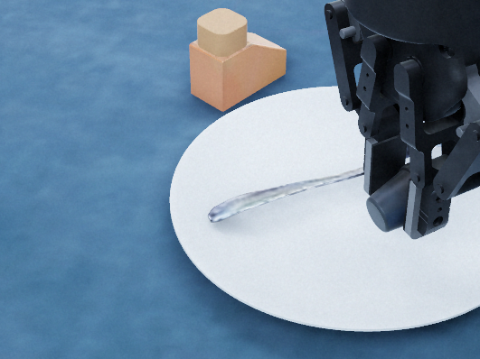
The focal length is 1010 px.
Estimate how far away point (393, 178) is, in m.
0.534
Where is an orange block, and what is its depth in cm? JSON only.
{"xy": [230, 68], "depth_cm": 64.7}
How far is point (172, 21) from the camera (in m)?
0.751
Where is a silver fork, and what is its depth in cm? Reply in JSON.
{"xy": [263, 195], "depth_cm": 56.7}
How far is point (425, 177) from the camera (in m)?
0.487
